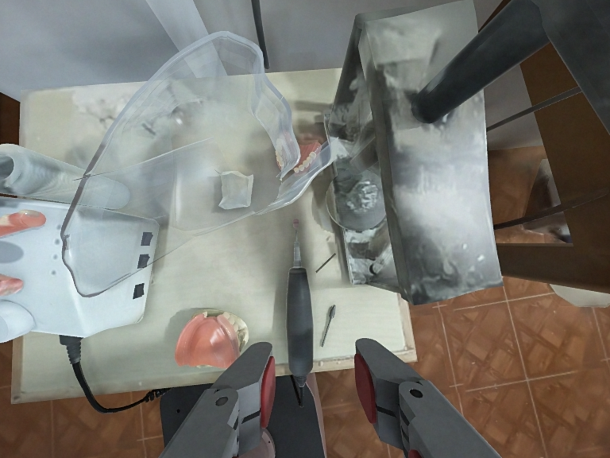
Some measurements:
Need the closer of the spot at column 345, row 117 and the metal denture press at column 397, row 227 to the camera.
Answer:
the metal denture press at column 397, row 227
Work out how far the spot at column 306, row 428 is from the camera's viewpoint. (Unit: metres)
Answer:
0.573 metres
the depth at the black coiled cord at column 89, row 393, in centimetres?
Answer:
19.6 centimetres
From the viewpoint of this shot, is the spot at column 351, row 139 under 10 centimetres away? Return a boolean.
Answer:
false
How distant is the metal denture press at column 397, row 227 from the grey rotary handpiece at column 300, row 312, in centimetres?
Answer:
13.5 centimetres
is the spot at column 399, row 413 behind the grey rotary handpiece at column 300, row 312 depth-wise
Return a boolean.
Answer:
false
